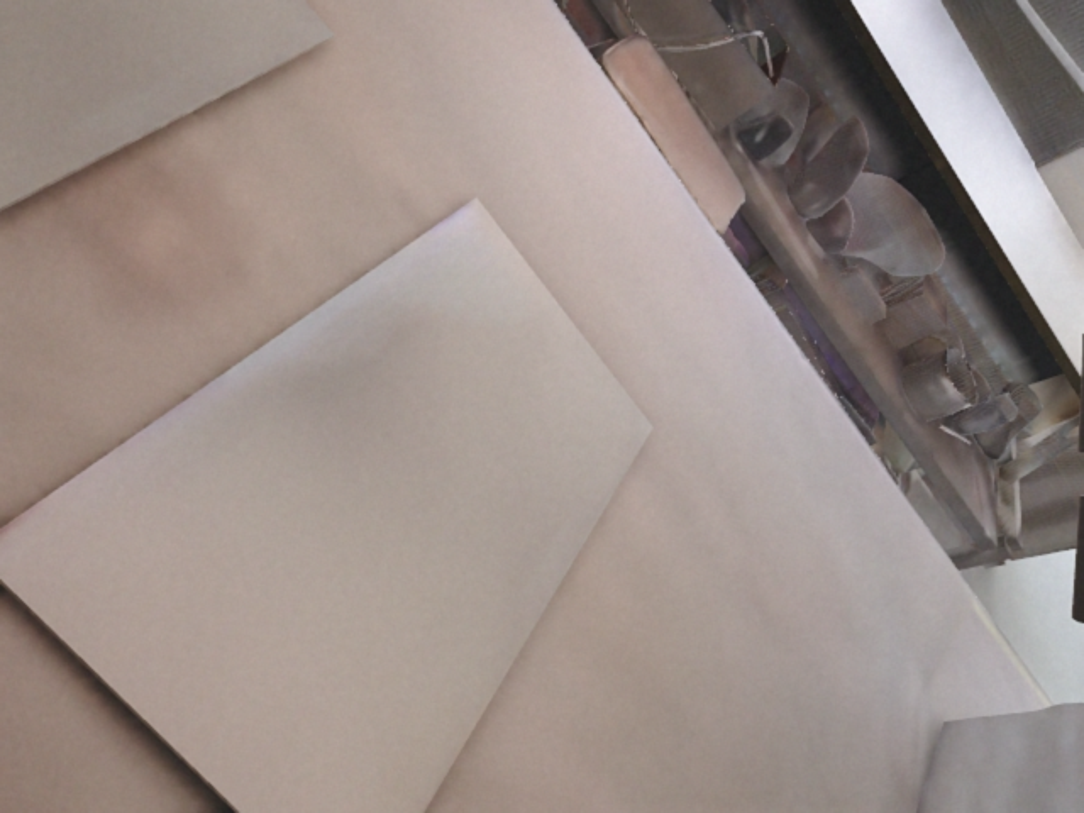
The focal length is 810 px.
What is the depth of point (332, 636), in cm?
31.0
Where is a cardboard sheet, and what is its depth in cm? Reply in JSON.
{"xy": [271, 520], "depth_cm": 31.1}
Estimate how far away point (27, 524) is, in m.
0.26
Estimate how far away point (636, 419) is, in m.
0.50
